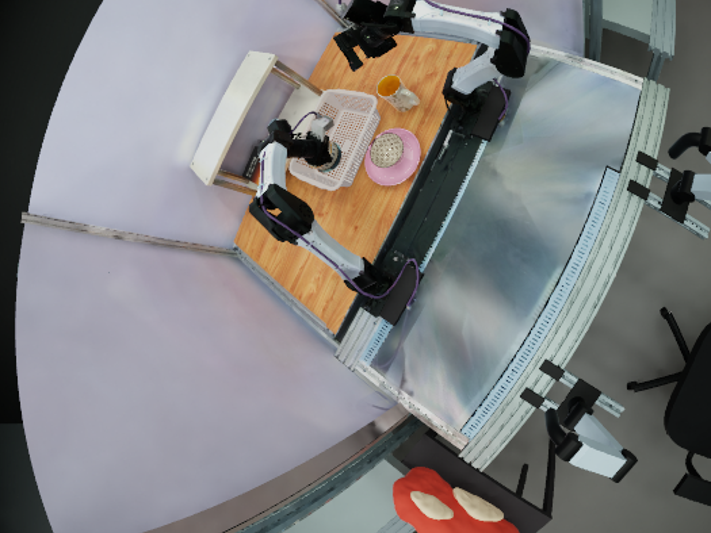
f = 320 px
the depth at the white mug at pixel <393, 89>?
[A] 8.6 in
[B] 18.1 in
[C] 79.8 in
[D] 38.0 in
D
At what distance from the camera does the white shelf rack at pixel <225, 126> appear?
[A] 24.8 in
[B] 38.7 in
B
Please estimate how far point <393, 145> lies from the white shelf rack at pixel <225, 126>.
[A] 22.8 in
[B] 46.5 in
A
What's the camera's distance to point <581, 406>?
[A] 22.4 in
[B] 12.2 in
A
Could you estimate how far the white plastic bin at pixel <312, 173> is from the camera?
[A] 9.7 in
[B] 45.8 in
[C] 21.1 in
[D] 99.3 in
B
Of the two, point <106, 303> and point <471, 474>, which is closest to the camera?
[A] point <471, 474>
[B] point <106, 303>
B
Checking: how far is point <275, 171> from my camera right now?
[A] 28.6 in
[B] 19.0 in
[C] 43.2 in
A
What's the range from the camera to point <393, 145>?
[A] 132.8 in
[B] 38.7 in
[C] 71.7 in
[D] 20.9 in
B
